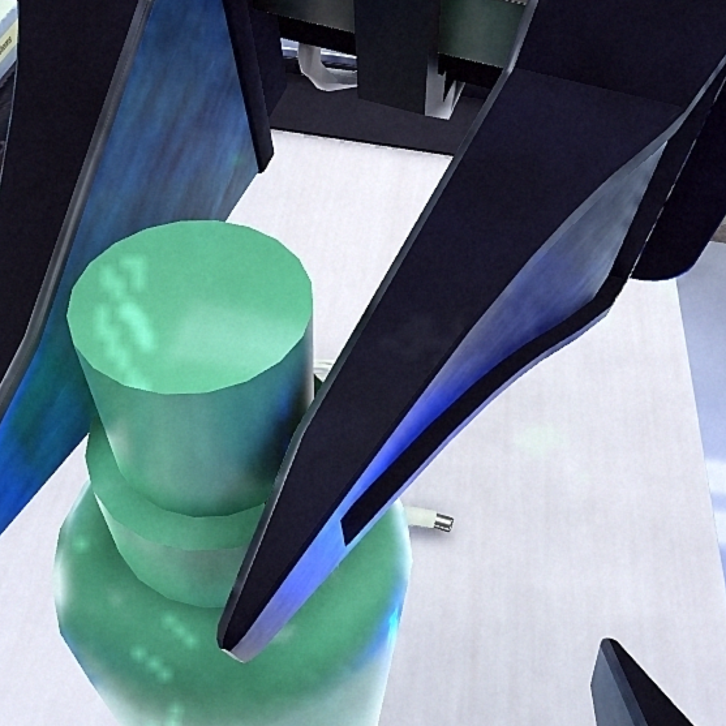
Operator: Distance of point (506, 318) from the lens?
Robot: About 85 millimeters.
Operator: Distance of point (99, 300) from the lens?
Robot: About 67 millimeters.
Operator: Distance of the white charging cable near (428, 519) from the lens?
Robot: About 301 millimeters.
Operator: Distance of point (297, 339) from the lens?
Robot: About 66 millimeters.
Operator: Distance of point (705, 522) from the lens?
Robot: About 315 millimeters.
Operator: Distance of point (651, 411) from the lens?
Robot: About 347 millimeters.
